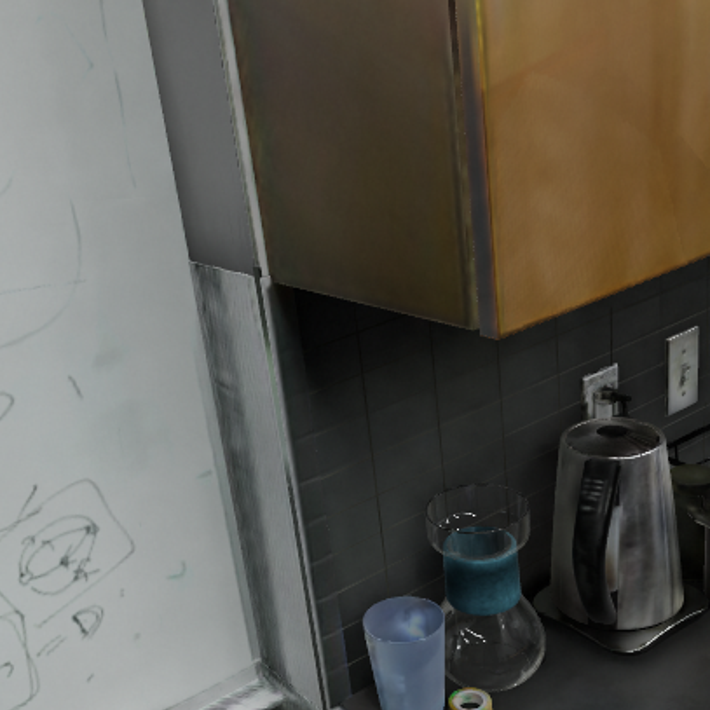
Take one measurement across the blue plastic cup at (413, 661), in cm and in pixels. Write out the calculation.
Physical size ≈ 8.0 cm
Edge pixels: (370, 661), (444, 661)
Apparent size = 444 - 370 = 74 px
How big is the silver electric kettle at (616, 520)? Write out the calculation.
Physical size ≈ 25.4 cm
Edge pixels: (616, 415), (616, 631)
Apparent size = 631 - 415 = 216 px
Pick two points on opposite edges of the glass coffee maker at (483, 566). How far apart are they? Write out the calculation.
Physical size ≈ 23.1 cm
Edge pixels: (473, 485), (500, 690)
Apparent size = √((500 - 473)² + (690 - 485)²) = 207 px
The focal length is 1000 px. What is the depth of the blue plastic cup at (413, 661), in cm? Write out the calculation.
Depth = focal length × physical size / apparent size = 1000 × 8.0 / 74 = 108.1 cm
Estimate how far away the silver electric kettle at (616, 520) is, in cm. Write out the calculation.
Depth = focal length × physical size / apparent size = 1000 × 25.4 / 216 = 117.6 cm
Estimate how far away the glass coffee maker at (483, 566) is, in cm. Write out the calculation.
Depth = focal length × physical size / apparent size = 1000 × 23.1 / 207 = 111.6 cm
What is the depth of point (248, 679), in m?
1.274
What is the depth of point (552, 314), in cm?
75.1
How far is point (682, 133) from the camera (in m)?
0.780
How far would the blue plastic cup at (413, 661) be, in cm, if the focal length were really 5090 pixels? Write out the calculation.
Depth = focal length × physical size / apparent size = 5090 × 8.0 / 74 = 550.3 cm
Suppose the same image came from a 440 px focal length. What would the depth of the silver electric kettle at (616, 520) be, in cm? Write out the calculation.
Depth = focal length × physical size / apparent size = 440 × 25.4 / 216 = 51.7 cm
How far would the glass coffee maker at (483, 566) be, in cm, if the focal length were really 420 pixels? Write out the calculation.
Depth = focal length × physical size / apparent size = 420 × 23.1 / 207 = 46.9 cm
